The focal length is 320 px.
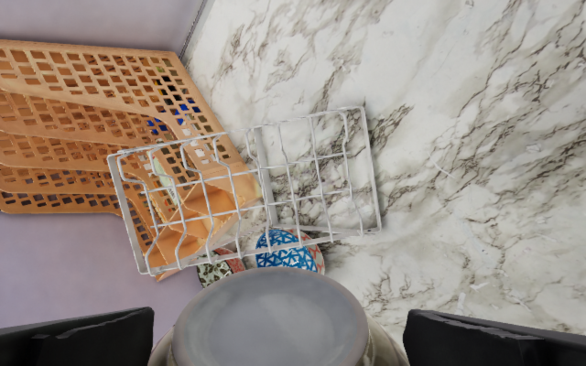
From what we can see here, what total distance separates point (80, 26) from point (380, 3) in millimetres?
414

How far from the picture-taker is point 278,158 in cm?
48.7

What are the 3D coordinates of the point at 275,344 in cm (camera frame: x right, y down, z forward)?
(-0.5, 4.5, 8.8)

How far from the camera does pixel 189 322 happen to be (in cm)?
9.2

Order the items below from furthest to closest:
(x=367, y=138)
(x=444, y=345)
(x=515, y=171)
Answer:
(x=367, y=138), (x=515, y=171), (x=444, y=345)

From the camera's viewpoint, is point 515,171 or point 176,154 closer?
point 515,171

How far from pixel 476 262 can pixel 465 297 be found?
0.158 feet

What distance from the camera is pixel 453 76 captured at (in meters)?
0.314

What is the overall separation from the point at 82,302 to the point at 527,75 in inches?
29.02

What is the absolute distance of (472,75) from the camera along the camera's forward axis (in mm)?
304

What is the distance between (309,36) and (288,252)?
31.7 centimetres

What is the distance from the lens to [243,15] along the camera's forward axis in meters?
0.462

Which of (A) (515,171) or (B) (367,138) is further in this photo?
(B) (367,138)

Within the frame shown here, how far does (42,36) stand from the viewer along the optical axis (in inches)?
17.02

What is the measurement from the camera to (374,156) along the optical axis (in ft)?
1.273

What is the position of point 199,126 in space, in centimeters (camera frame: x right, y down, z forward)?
(-15.9, -9.5, 53.6)

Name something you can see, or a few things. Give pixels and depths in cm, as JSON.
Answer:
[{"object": "orange plastic file organizer", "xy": [48, 97], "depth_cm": 39.7}, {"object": "white wire dish rack", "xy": [123, 201], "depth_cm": 39.2}]

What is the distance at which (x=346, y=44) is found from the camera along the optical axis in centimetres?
37.5
